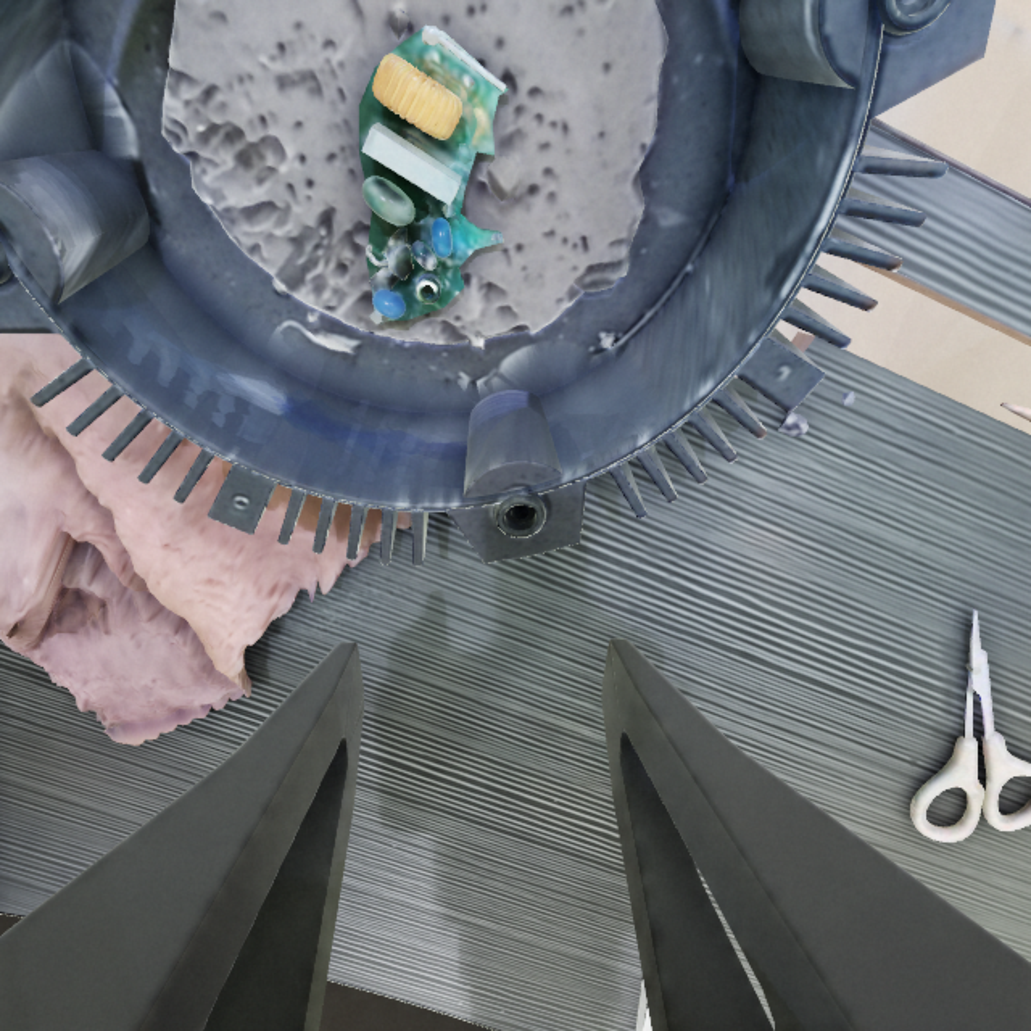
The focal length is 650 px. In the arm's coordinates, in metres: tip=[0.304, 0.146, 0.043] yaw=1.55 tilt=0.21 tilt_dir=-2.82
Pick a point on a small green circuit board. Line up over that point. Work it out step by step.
Small green circuit board: pixel (429, 169)
Spot straight below the gripper: (496, 551)
Error right in the image ≈ -0.014 m
Error up in the image ≈ 0.081 m
Image right, in the arm's axes = (cos(yaw), sin(yaw)) = (cos(1.55), sin(1.55)) = (0.021, 1.000)
Image up, in the arm's axes = (-sin(yaw), cos(yaw)) = (-1.000, 0.021)
Move = error right · image right + error up · image up = -0.014 · (0.021, 1.000) + 0.081 · (-1.000, 0.021) = (-0.081, -0.012) m
New position = tip + move = (0.304, 0.146) + (-0.081, -0.012) = (0.223, 0.134) m
Length of the move = √((-0.081)² + (-0.012)²) = 0.082 m
Lined up before the move (within 0.02 m)? 0.082 ≥ 0.02, so no
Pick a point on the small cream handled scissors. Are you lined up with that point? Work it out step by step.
Small cream handled scissors: pixel (993, 741)
Spot straight below the gripper: (496, 551)
Error right in the image ≈ 0.170 m
Error up in the image ≈ -0.086 m
Image right, in the arm's axes = (cos(yaw), sin(yaw)) = (cos(1.55), sin(1.55)) = (0.021, 1.000)
Image up, in the arm's axes = (-sin(yaw), cos(yaw)) = (-1.000, 0.021)
Move = error right · image right + error up · image up = 0.170 · (0.021, 1.000) + (-0.086) · (-1.000, 0.021) = (0.090, 0.168) m
New position = tip + move = (0.304, 0.146) + (0.090, 0.168) = (0.394, 0.314) m
Length of the move = √(0.090² + 0.168²) = 0.191 m
Lined up (within 0.02 m)? 0.191 ≥ 0.02, so no
